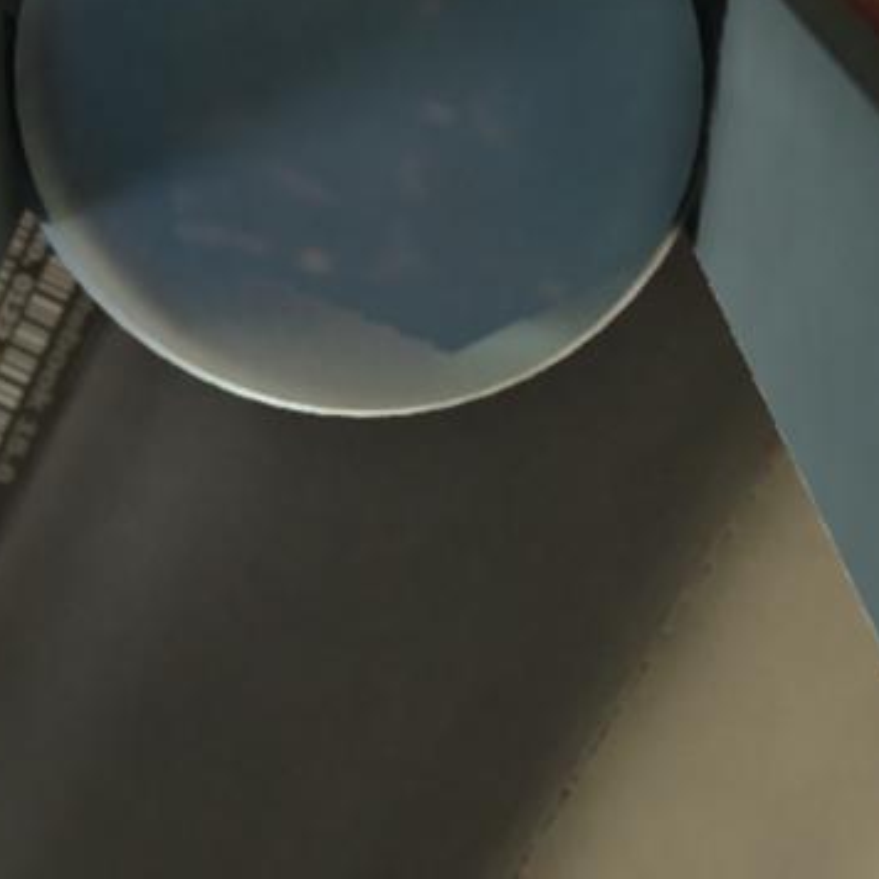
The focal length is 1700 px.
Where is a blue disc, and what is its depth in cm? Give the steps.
Location: (420, 13)
Edge pixels: (4, 64), (713, 64)
Size in pixels = 713 - 4 = 709 px
Physical size ≈ 4.1 cm
Distance from the camera = focal length · physical size / size in pixels = 1700 · 4.1 / 709 = 9.8 cm
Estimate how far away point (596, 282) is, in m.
0.105
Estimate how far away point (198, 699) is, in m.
0.165
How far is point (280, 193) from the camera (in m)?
0.103
